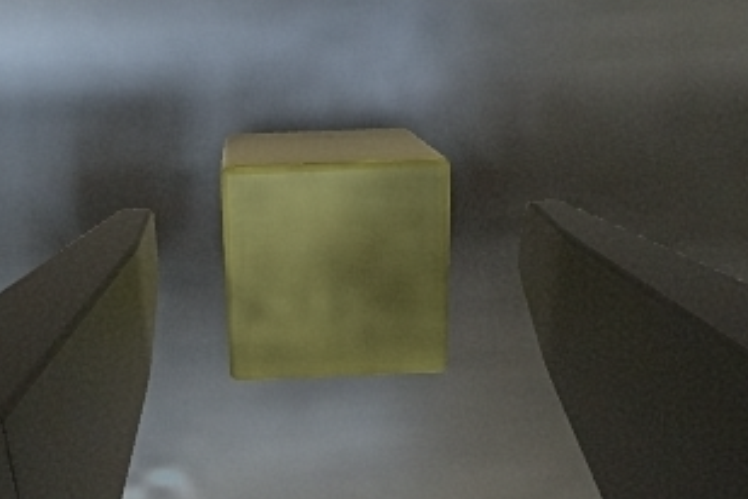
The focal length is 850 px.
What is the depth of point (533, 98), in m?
0.127
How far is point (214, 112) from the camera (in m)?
0.125
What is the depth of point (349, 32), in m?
0.123
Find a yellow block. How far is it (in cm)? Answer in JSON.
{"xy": [335, 202], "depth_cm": 10.1}
